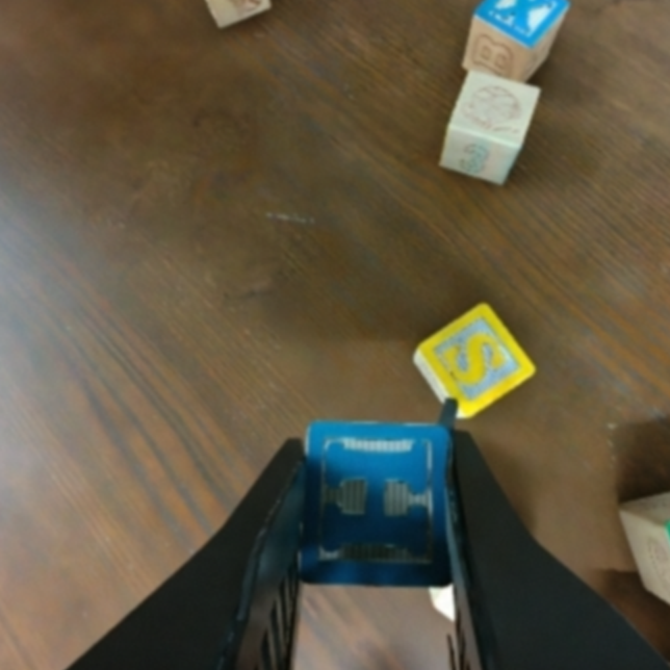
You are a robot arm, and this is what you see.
- Determine whether the wooden block @ (x=472, y=374) is within 4.5 centimetres of the end-effector fingertips. True or false?
- False
